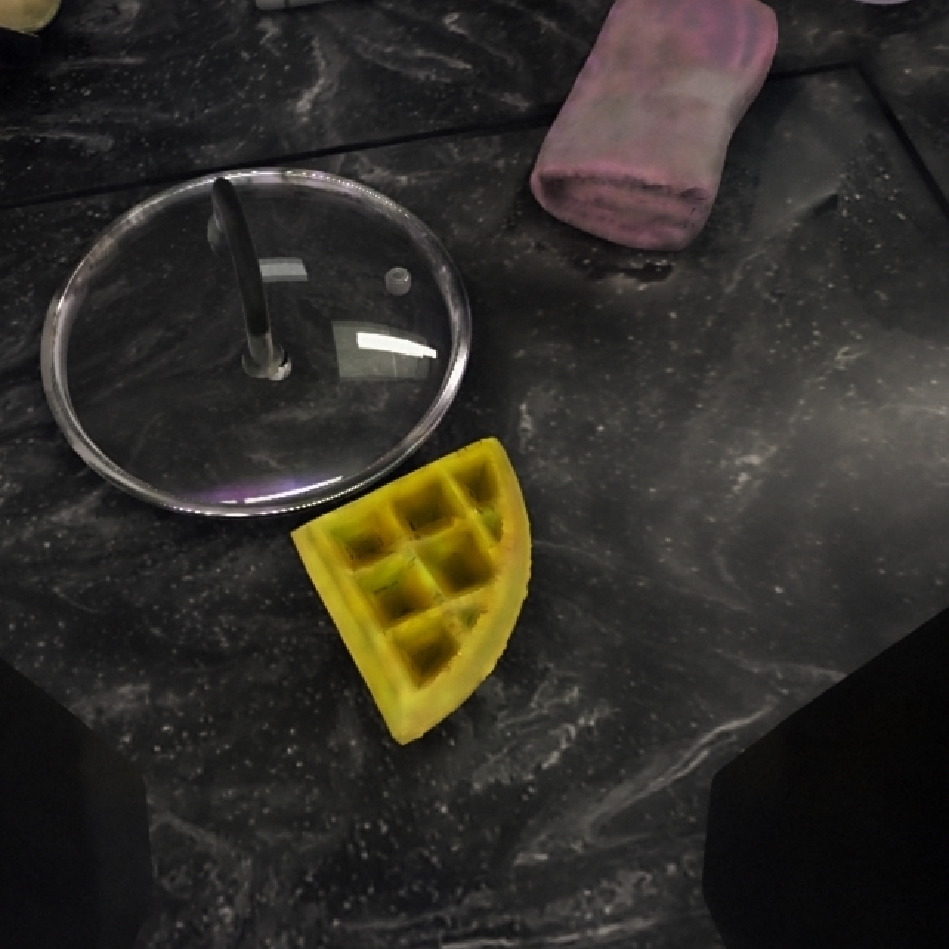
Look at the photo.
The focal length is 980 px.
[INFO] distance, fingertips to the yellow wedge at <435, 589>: 22.9 cm
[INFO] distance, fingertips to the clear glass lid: 30.5 cm
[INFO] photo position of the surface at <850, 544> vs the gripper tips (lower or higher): higher
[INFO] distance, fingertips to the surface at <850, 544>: 31.5 cm
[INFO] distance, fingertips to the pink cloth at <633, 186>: 36.5 cm
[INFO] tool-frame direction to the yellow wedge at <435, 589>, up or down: down
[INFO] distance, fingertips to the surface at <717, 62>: 43.8 cm
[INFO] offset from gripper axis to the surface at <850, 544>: right 15.9 cm, down 5.5 cm
